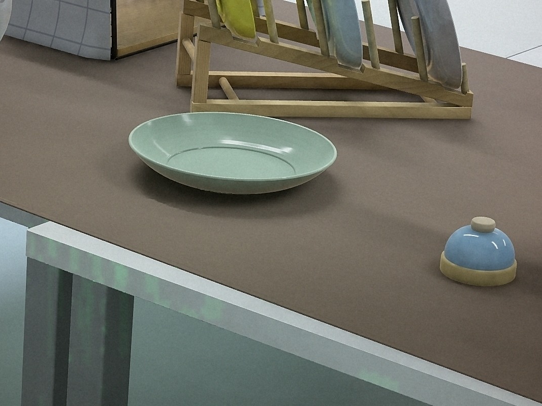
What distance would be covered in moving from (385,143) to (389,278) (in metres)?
0.366

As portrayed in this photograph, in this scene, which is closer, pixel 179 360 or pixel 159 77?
pixel 159 77

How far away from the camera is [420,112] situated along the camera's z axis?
2.189m

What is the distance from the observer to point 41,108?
6.974 feet

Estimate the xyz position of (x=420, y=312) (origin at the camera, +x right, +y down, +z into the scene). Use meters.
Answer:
(0.122, 0.089, 1.695)

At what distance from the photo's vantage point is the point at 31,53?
2.311m

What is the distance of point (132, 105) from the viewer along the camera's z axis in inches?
85.02

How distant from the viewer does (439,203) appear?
1.947 metres

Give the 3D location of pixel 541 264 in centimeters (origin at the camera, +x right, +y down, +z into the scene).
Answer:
(23.6, 5.3, 182.0)

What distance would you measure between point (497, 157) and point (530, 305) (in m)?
0.386

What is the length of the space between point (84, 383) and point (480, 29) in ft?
2.992

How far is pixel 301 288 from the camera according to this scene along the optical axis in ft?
5.659

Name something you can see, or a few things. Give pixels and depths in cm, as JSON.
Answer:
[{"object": "light green plate", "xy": [246, 145], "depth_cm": 203.6}, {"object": "wooden plate rack", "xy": [184, 76], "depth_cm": 223.1}]

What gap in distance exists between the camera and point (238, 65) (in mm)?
2328

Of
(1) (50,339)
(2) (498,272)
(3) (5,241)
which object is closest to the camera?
(2) (498,272)

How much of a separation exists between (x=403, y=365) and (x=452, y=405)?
50mm

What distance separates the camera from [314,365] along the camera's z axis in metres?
3.421

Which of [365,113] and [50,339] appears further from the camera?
[365,113]
